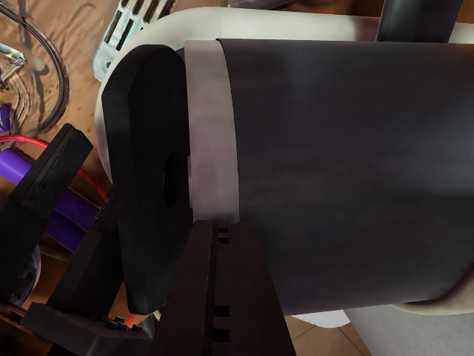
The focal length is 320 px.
can u tell if the surface at <406, 336> is left or right of gripper
Answer:
right
Before grasping the red wire at pixel <31, 140>, does the gripper need to go left?
Answer:
yep
alignment move for the surface at <373, 198>? Spell it out.
Answer:
four centimetres to the right, one centimetre up
How far is the red wire at pixel <31, 140> in front of your fingers, counting only the gripper's forward direction? Spell it out.
Answer:
fourteen centimetres
Are my fingertips within 6 centimetres of the surface at <273, 169>?
Answer:
yep
How far should I advance the hand so its fingertips are level with the surface at <406, 336>? Spell it out.
Answer:
twenty-one centimetres
